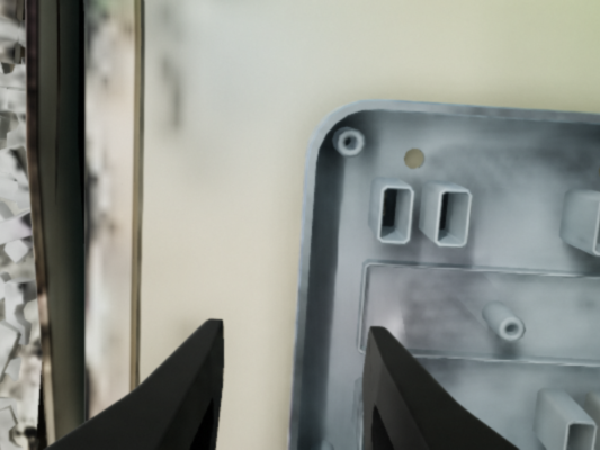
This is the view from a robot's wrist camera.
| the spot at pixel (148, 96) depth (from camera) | 6.2 inches |
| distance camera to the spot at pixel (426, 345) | 6.5 inches |
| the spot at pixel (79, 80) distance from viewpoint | 7.1 inches |
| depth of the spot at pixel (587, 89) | 6.2 inches |
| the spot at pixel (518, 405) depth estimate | 6.7 inches |
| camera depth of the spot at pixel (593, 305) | 6.5 inches |
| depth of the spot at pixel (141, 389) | 3.2 inches |
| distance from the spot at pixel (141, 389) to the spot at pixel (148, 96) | 3.8 inches |
